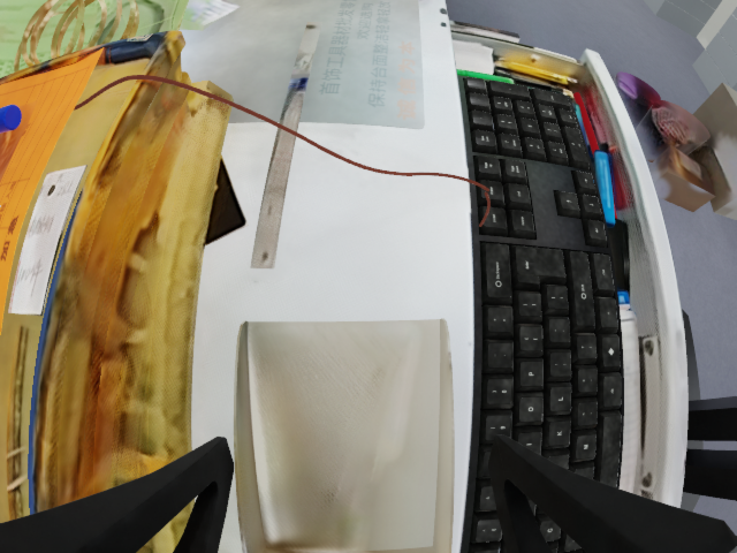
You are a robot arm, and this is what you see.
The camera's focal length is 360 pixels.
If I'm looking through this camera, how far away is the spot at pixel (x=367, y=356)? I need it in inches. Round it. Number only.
5
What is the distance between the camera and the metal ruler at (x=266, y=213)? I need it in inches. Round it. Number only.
6
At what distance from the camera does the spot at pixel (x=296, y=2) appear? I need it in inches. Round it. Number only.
8
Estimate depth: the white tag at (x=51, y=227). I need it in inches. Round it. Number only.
3
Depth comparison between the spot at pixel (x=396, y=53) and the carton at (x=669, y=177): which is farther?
carton at (x=669, y=177)
